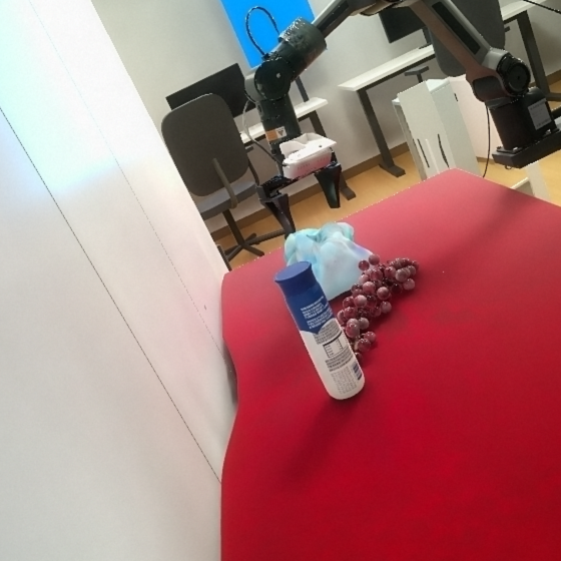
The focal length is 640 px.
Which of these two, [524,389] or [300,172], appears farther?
[300,172]

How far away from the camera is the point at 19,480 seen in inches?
14.45

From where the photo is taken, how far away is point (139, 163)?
4.011 feet

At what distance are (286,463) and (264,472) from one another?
26 mm

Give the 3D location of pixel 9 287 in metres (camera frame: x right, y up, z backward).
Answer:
(-0.194, -0.005, -0.465)

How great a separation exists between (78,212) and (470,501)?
0.492 m

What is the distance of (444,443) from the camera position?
0.631m

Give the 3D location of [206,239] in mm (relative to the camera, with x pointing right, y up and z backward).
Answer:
(-188, 104, -1653)

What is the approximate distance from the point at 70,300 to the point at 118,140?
62.6cm

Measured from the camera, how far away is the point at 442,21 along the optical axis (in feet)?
3.591

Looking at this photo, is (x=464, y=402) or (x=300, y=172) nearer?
(x=464, y=402)

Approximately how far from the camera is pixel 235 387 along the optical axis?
3.728 feet

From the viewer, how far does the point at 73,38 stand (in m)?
1.154

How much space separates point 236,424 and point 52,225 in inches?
14.79

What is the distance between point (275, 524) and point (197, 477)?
0.336ft

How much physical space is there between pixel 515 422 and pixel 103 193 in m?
0.576

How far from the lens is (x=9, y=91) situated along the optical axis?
669mm

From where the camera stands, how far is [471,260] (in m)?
0.991

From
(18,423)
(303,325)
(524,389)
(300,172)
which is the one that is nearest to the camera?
(18,423)

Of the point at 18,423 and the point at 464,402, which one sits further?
the point at 464,402

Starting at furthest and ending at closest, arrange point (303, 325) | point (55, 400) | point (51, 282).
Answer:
point (303, 325) > point (51, 282) > point (55, 400)

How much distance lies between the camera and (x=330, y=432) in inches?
29.00

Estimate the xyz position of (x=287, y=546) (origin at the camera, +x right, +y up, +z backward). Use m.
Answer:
(0.006, -0.249, -0.597)
